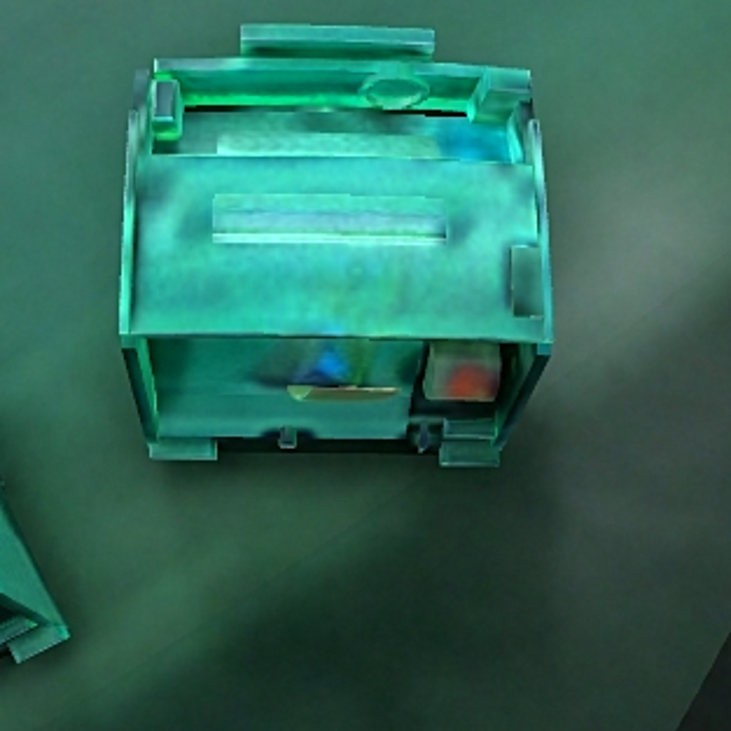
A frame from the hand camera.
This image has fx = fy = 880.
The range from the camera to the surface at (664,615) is 188 mm.
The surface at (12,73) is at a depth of 191 mm.
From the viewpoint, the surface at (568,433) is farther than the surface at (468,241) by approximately 44 mm.
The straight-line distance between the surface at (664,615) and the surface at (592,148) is 109 mm.
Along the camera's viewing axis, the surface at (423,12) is 204 mm out.
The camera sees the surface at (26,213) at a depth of 186 mm.
